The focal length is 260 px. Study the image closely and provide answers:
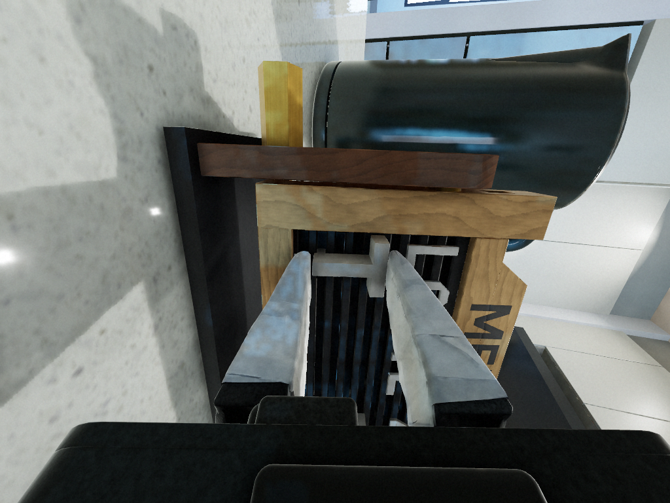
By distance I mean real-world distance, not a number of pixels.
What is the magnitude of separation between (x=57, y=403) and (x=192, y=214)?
0.069 metres

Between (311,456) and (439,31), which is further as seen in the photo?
(439,31)

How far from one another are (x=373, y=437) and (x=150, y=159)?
108 millimetres

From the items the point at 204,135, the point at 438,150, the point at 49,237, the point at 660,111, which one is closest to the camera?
the point at 49,237

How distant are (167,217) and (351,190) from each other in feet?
0.240

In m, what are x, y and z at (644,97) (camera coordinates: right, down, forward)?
(1.418, -0.705, 1.193)

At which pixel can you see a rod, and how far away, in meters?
(285, 93), 0.101 meters

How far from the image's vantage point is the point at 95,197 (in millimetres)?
78

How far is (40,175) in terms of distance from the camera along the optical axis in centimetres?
6.5

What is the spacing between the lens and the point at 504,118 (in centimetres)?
20.0

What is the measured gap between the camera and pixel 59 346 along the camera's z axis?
0.073 m

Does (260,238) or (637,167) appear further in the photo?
(637,167)

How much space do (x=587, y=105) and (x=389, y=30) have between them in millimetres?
1558

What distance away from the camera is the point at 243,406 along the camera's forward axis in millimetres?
53

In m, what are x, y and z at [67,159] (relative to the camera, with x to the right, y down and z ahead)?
(-0.072, -0.025, 0.070)

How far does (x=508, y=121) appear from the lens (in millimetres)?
200

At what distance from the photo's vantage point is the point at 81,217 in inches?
2.95

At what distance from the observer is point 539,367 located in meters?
1.233
